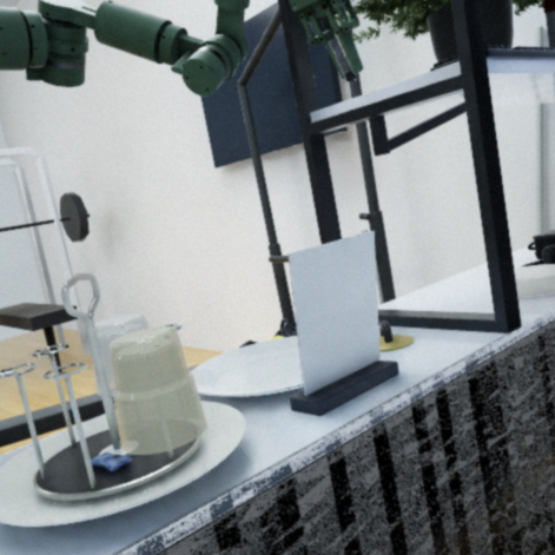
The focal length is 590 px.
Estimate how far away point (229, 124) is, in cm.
295.2
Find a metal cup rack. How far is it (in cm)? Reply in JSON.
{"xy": [71, 481], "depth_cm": 58.1}
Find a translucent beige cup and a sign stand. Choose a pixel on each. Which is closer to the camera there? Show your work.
Translucent beige cup: pixel (144, 355), depth ≈ 54.0 cm
Sign stand: pixel (347, 351), depth ≈ 75.5 cm
Compare the depths: 54.0 < 75.5
Closer: translucent beige cup
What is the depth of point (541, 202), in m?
1.885
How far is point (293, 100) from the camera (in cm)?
256.7
